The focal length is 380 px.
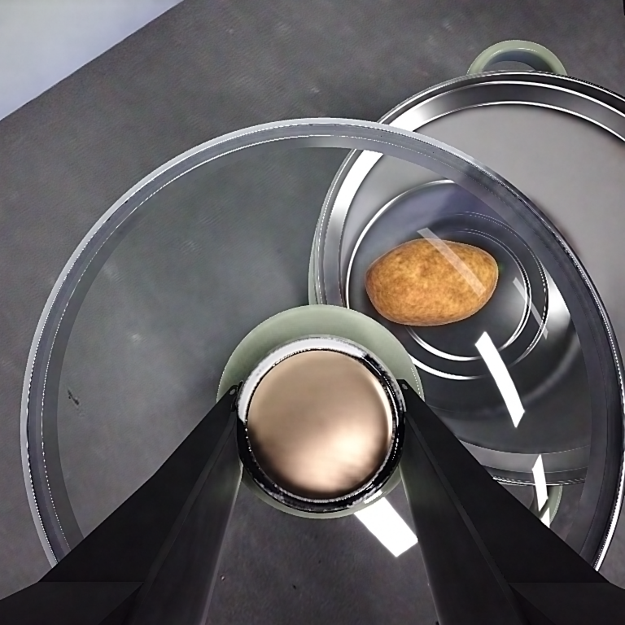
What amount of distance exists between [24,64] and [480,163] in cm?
43.2

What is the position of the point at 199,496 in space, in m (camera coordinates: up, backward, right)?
(-0.037, -0.075, -0.023)

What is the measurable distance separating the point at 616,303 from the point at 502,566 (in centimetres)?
28.6

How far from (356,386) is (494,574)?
46 mm

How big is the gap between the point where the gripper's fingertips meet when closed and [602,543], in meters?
0.122

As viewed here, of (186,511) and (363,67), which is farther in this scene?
(363,67)

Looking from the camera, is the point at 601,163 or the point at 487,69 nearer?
the point at 601,163

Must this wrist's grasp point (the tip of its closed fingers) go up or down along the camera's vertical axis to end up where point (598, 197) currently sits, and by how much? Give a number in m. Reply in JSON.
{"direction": "up", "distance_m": 0.107}

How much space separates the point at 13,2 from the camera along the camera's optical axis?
1.024 feet

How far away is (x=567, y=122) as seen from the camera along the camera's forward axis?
23.6 centimetres

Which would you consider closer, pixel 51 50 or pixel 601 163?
pixel 601 163

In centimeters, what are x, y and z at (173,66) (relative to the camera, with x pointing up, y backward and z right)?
(25.2, -38.3, -14.2)

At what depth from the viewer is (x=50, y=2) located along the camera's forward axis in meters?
0.328

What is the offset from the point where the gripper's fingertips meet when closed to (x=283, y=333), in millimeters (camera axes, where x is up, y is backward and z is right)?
(19, -10, -12)

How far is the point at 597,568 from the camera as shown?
136mm

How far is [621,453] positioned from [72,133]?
19.17 inches

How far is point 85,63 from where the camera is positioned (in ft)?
1.275

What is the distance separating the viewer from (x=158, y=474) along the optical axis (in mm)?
79

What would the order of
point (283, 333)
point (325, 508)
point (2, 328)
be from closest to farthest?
1. point (325, 508)
2. point (283, 333)
3. point (2, 328)

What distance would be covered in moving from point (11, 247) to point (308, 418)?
404 mm

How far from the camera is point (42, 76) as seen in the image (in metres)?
0.374

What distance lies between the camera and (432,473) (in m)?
0.082

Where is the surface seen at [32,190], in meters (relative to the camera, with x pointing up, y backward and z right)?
(0.120, -0.369, -0.275)

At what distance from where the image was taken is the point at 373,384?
0.095 m

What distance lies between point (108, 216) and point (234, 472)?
0.393 feet

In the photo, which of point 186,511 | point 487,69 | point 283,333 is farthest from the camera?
point 487,69

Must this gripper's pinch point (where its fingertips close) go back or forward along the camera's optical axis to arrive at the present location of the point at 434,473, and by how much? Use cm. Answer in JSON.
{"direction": "back", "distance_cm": 3.3}
